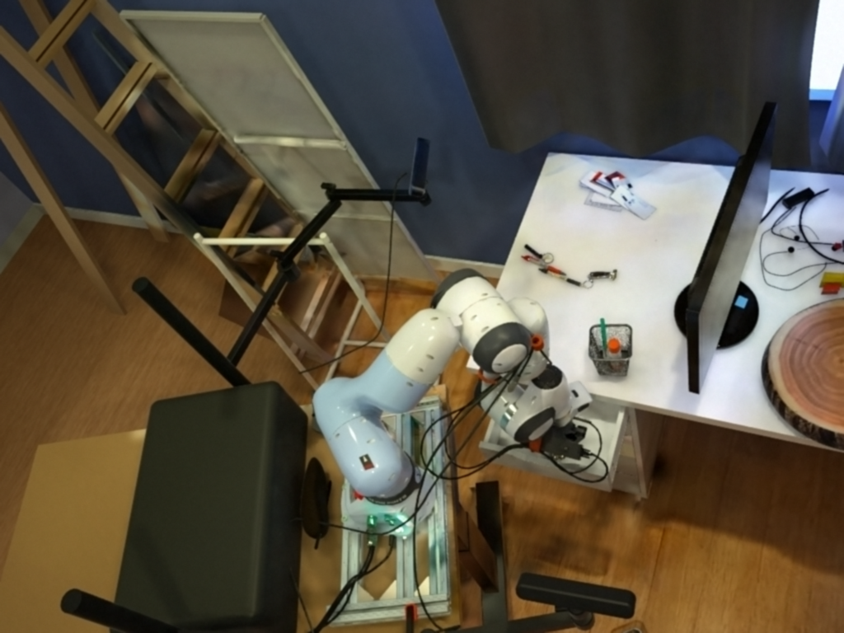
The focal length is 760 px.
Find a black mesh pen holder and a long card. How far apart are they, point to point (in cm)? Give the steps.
Black mesh pen holder: pixel (606, 369), depth ≈ 181.6 cm
Long card: pixel (640, 212), depth ≈ 208.7 cm
Difference across the image ≈ 44.1 cm
Depth difference = 208.7 − 181.6 = 27.1 cm
Total distance = √(difference across the image² + depth difference²) = √(44.1² + 27.1²) = 51.8 cm
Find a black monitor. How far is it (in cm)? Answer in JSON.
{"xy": [700, 308], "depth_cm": 140.3}
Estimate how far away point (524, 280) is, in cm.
207.6
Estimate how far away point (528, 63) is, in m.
1.952
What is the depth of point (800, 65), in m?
1.631
